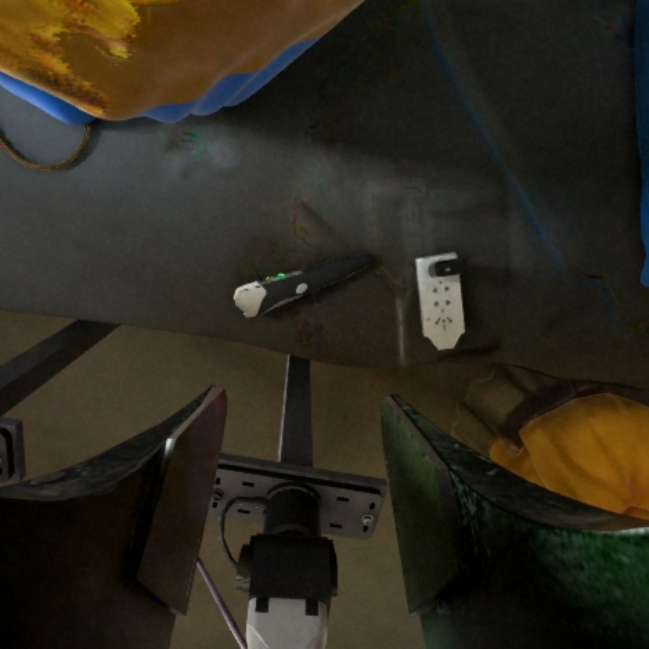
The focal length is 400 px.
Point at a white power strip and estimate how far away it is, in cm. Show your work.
Position in the image: (447, 323)
Edge pixels: (436, 254), (445, 348)
Apparent size = sqrt((445 - 436)^2 + (348 - 254)^2) = 94 px
Real size: about 12.2 cm
Depth = focal length * real size / apparent size = 400 * 12.2 / 94 = 51.9 cm
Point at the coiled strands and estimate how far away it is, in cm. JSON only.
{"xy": [78, 151], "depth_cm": 46.9}
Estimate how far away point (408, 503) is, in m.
0.110
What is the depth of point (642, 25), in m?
0.399
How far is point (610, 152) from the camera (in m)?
0.454
